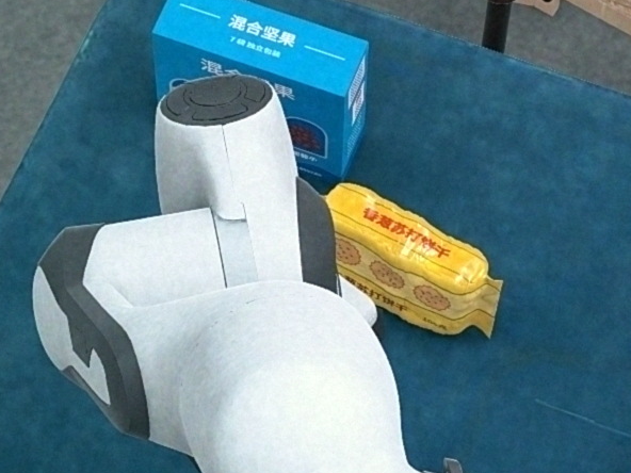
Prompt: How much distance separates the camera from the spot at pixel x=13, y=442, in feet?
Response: Close to 6.9 ft.

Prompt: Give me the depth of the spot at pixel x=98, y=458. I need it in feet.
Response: Around 6.9 ft.

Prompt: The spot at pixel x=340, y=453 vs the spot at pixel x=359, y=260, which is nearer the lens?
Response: It looks like the spot at pixel x=340, y=453 is nearer.

